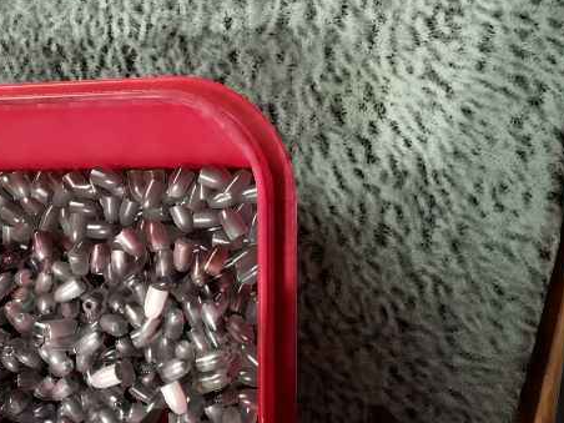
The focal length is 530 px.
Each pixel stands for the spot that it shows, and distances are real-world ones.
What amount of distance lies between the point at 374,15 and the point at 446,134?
3.3cm

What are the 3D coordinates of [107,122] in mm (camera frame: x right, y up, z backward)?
(-31, 16, -93)

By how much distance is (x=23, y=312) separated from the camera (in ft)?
0.431

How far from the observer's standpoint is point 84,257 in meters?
0.128

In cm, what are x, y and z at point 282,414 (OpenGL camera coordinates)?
(0.0, -3.1, -8.2)

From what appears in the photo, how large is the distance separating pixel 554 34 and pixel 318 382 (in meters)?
0.099

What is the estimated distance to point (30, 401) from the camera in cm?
13.8

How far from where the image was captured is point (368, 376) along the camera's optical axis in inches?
5.19

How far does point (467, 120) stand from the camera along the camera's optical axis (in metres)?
0.124

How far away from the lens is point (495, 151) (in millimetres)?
123

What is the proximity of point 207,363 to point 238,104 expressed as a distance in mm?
68

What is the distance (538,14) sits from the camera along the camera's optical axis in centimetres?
12.2

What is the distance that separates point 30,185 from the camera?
13.4 cm

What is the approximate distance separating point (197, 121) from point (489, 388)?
0.094 m

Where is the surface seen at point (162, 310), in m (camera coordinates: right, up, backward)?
(-0.029, -0.023, -0.125)

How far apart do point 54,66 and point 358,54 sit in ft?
0.265

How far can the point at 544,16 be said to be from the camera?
0.400 feet

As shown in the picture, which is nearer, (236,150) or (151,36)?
(236,150)

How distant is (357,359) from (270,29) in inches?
3.32
